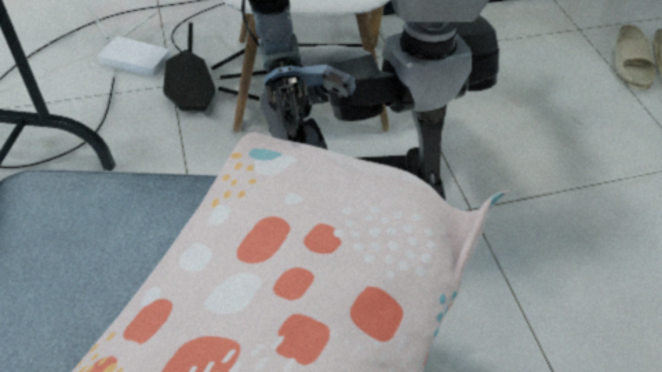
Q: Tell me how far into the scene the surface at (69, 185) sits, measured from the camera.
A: It's 1.19 m away.
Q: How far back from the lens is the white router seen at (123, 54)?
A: Approximately 2.00 m.
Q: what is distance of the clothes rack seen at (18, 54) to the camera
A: It's roughly 1.53 m from the lens.
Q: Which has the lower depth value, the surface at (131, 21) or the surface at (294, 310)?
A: Closer: the surface at (294, 310)
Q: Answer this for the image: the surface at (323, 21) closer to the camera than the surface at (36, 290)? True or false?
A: false
